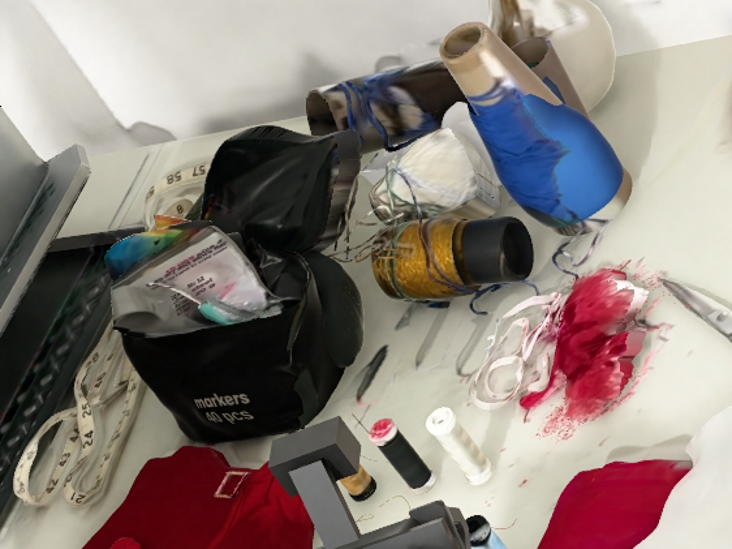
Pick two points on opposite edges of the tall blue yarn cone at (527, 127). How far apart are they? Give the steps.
Real size ≈ 6.4 cm
Edge pixels: (492, 164), (558, 97)
Size in the image = sqrt((558 - 492)^2 + (164 - 97)^2) = 94 px
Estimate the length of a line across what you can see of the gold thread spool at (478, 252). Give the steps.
Real size ≈ 7.4 cm
Edge pixels: (428, 252), (533, 252)
Size in the image = 533 - 428 = 105 px
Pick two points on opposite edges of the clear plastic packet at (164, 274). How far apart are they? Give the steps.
Real size ≈ 9.7 cm
Edge pixels: (113, 282), (251, 263)
Size in the image = sqrt((251 - 113)^2 + (282 - 263)^2) = 139 px
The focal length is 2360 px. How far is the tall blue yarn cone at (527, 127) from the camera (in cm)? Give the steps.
Distance = focal length * real size / size in the image = 2360 * 6.4 / 94 = 160.7 cm
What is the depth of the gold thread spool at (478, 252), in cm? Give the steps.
Distance = focal length * real size / size in the image = 2360 * 7.4 / 105 = 166.3 cm
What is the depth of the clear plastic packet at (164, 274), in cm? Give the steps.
Distance = focal length * real size / size in the image = 2360 * 9.7 / 139 = 164.7 cm
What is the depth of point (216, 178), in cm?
173.1
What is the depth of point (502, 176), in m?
1.627
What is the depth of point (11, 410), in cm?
185.0
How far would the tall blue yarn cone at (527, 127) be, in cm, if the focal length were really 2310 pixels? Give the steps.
Distance = focal length * real size / size in the image = 2310 * 6.4 / 94 = 157.3 cm
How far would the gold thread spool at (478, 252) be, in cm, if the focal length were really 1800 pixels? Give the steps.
Distance = focal length * real size / size in the image = 1800 * 7.4 / 105 = 126.9 cm
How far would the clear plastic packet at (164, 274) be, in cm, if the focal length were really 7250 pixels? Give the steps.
Distance = focal length * real size / size in the image = 7250 * 9.7 / 139 = 505.9 cm
